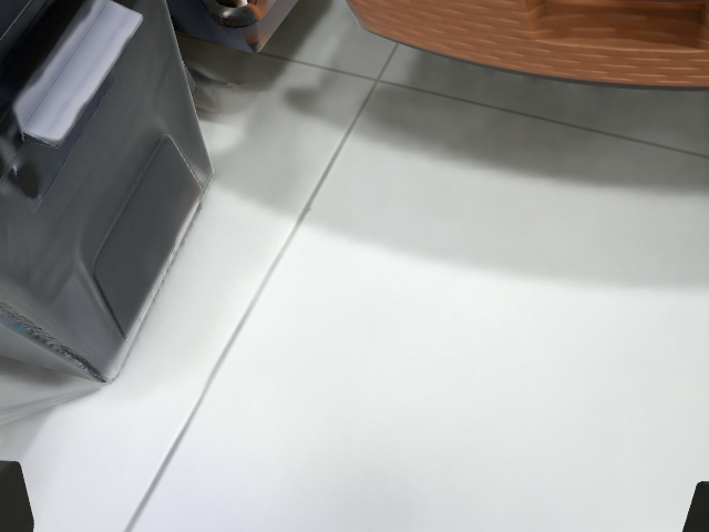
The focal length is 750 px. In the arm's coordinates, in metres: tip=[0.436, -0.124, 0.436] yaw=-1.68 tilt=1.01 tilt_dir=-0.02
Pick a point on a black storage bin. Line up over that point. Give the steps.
Black storage bin: at (52, 336)
Spot straight below the gripper: below the picture
Offset right in the picture: about -0.248 m
Offset up in the picture: about 0.178 m
Picture right, in the arm's axes = (cos(yaw), sin(yaw)) = (cos(-1.68), sin(-1.68)) = (-0.109, -0.994)
Picture up, in the arm's axes = (-sin(yaw), cos(yaw)) = (0.994, -0.109)
Move = offset right * picture right + offset up * picture up = -0.248 * (-0.109, -0.994) + 0.178 * (0.994, -0.109) = (0.204, 0.227) m
New position = tip + move = (0.436, -0.124) + (0.204, 0.227) = (0.640, 0.103) m
Distance to move = sqrt(0.204^2 + 0.227^2) = 0.305 m
Lined up already (within 0.02 m)? 0.305 >= 0.02, so no
